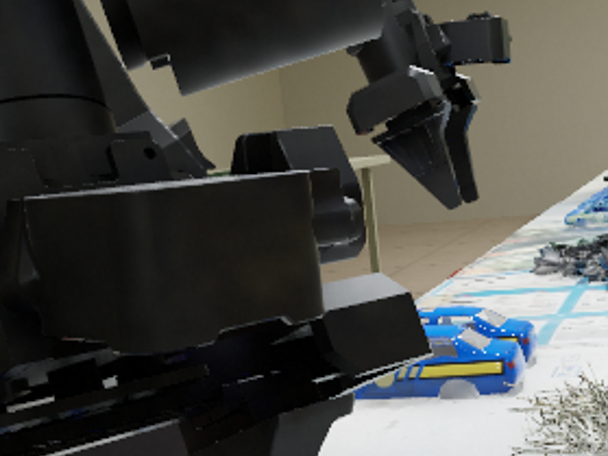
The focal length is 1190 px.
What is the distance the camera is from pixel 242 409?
0.308m

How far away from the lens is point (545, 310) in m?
0.945

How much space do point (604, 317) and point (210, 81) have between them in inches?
23.98

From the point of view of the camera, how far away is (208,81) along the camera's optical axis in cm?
31.4

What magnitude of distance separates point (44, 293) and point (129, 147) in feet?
0.176

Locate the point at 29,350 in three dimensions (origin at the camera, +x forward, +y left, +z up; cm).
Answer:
(26.0, 5.7, -2.6)

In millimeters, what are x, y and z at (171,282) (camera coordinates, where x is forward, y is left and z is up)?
(229, 25, -10)

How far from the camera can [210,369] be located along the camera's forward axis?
0.315 metres

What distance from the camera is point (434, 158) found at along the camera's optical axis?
860mm

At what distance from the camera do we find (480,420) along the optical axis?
0.614 metres

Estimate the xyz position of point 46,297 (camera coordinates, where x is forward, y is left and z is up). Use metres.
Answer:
(0.253, 0.052, -0.015)

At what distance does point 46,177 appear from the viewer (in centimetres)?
28.2

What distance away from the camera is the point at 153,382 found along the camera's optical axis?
290 millimetres

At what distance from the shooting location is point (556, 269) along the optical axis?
1.139 meters
